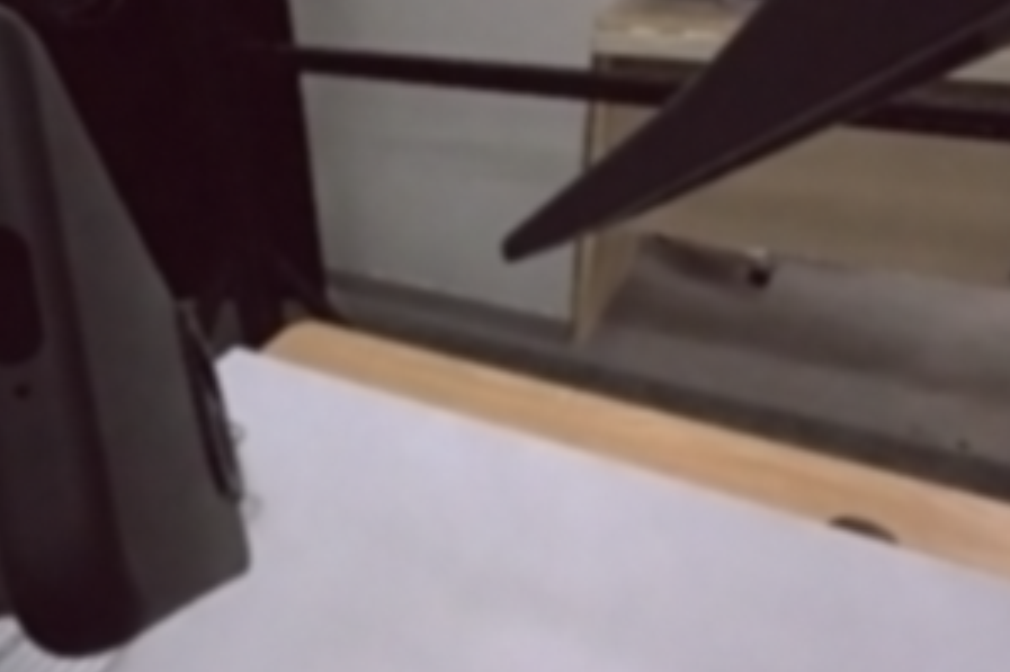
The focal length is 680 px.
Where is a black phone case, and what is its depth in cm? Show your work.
Position in the image: (116, 460)
Endpoints: (45, 54), (137, 637)
Size in pixels = sqrt((137 - 45)**2 + (637 - 54)**2) = 590 px
Physical size ~ 7.2 cm
Distance from the camera = focal length * physical size / size in pixels = 680 * 7.2 / 590 = 8.3 cm
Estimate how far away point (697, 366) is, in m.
1.647
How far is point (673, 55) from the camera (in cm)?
124.9
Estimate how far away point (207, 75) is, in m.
1.275
